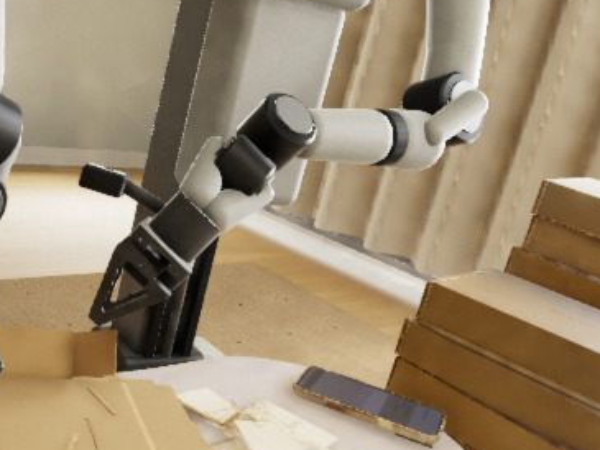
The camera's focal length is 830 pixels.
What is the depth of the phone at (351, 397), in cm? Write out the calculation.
True size ≈ 16.7 cm
Edge pixels: (297, 377), (441, 431)
Size in pixels = √((441 - 297)² + (431 - 377)²) = 154 px
Depth = focal length · true size / size in pixels = 830 · 16.7 / 154 = 90.0 cm
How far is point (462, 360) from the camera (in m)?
1.011
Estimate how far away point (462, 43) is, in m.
1.011
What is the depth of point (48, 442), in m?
0.713
